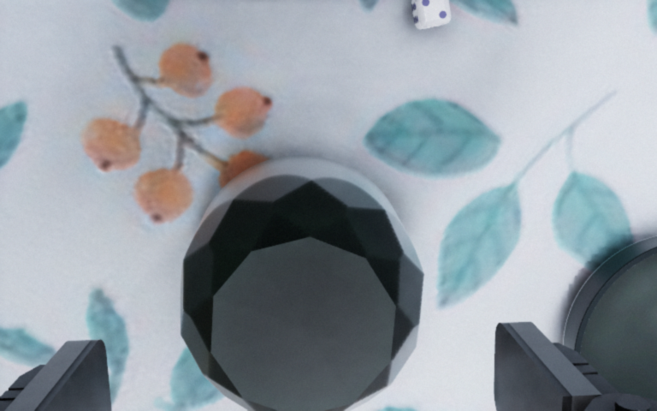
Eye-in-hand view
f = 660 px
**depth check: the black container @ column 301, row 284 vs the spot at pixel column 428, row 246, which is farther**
spot at pixel column 428, row 246

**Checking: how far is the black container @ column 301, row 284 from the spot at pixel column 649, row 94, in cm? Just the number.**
14.8

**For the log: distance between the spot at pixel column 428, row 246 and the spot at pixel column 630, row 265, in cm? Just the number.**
7.0

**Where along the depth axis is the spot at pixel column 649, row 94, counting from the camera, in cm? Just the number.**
23.2

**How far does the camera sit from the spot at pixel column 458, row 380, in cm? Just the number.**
24.9

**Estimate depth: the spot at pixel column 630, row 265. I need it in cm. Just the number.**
22.7

